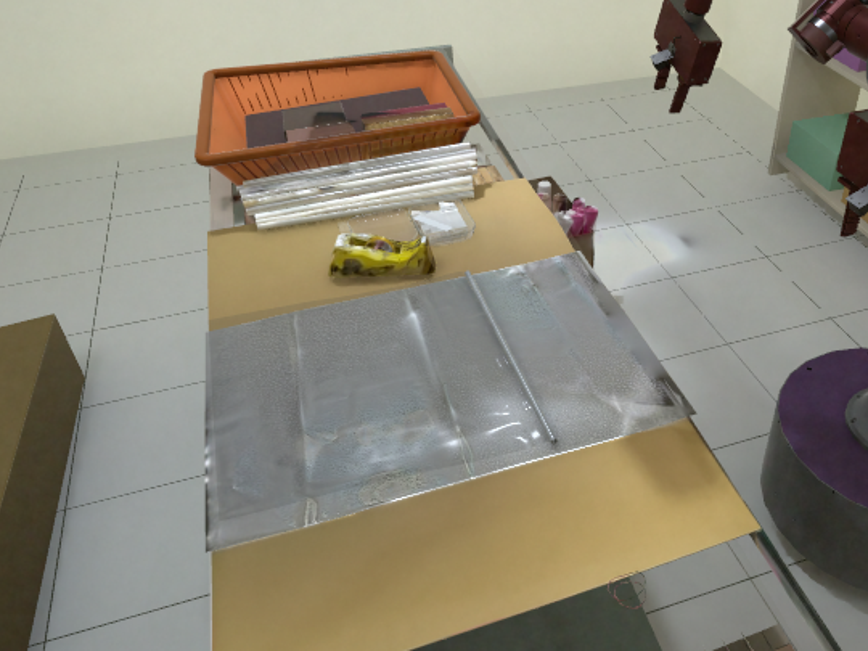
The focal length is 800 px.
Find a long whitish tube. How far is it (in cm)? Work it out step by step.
Position in the image: (452, 148)
Endpoints: (243, 185), (470, 145)
Apparent size = √((470 - 243)² + (185 - 145)²) = 230 px
True size ≈ 44.0 cm
Distance from the camera = focal length × true size / apparent size = 800 × 44.0 / 230 = 153.0 cm
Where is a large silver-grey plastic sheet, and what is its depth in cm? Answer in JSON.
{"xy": [560, 296], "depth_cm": 133.2}
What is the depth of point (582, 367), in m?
1.19
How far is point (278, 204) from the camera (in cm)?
150.9
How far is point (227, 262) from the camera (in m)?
1.43
